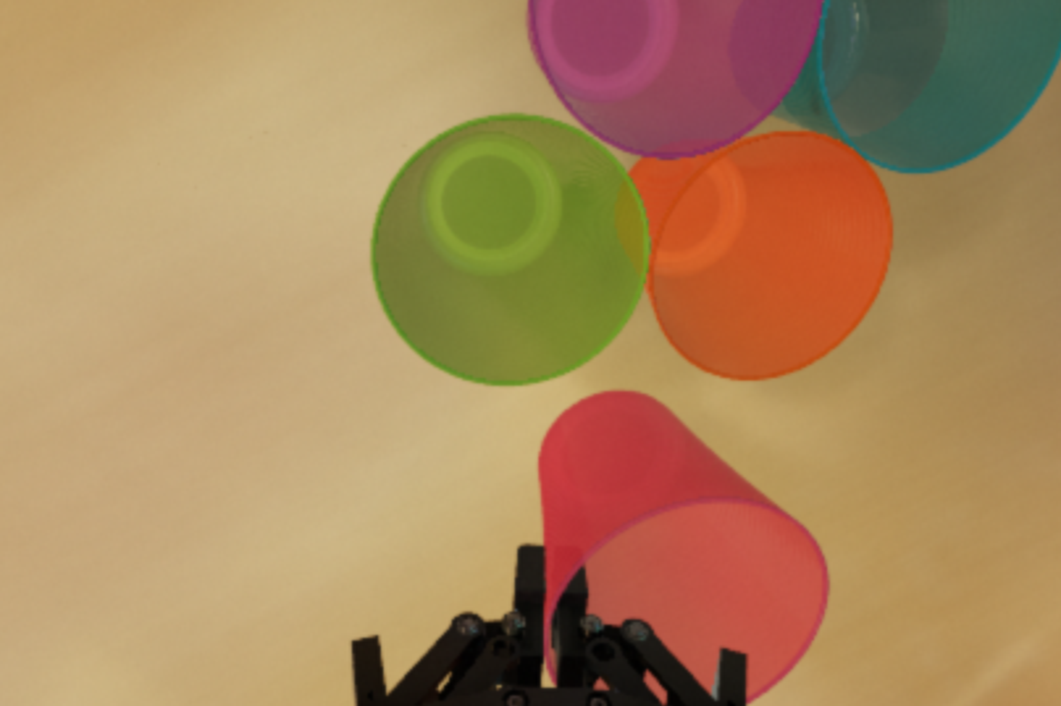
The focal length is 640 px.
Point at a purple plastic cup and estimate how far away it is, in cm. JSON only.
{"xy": [676, 3], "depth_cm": 22.5}
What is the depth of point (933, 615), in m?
0.380
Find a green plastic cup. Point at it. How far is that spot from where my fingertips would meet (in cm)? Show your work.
Where the fingertips would meet: pixel (547, 568), depth ≈ 17.4 cm
Green plastic cup: pixel (518, 248), depth ≈ 25.2 cm
Ahead = object depth - fingertip depth = 25.2 - 17.4 = 7.8 cm
Right of the fingertips ≈ -1.2 cm
Down from the fingertips ≈ -9.6 cm
Straight-line distance = √(ahead² + right² + down²) = √(7.8² + (-1.2)² + (-9.6)²) = 12.4 cm
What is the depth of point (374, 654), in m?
0.135
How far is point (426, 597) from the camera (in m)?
0.307
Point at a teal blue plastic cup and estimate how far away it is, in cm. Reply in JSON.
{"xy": [975, 56], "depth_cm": 20.0}
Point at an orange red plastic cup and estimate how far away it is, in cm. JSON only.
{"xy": [770, 292], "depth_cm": 23.1}
